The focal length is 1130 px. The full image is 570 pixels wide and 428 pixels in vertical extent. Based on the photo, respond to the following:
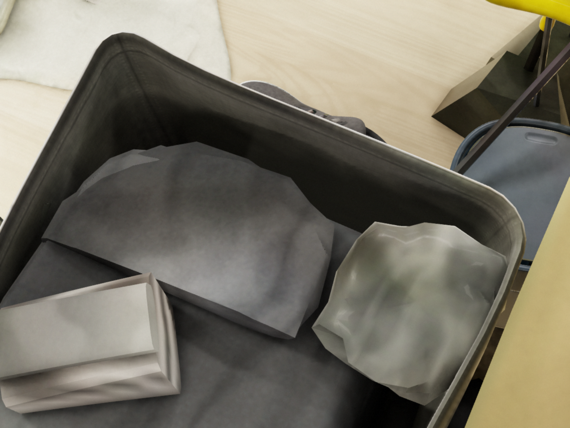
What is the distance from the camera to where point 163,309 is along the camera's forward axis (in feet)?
2.233

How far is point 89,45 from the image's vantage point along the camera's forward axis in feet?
3.724

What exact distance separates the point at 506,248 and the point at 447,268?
0.060m

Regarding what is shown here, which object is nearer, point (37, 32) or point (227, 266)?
point (227, 266)

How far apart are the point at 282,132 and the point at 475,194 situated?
0.153 meters

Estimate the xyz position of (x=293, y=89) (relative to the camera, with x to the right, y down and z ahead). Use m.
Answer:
(0.009, -0.121, 1.104)

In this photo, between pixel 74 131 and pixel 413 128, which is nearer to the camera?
pixel 74 131

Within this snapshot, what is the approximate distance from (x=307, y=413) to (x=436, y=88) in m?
0.499

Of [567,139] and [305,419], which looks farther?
[567,139]

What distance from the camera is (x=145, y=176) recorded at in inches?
29.41

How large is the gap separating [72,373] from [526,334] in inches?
10.29

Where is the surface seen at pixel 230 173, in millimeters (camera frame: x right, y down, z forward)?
(-36, -27, 740)

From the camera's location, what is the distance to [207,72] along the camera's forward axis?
0.753 m

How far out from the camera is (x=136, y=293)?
2.115 feet

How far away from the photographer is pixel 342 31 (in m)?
1.128

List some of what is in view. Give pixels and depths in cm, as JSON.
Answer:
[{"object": "pale rectangular block", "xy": [101, 317], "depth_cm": 64.7}, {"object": "yellow-handled utensil", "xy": [541, 78], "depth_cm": 86.5}]

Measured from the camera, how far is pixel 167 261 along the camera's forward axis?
709mm

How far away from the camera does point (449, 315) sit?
2.199 ft
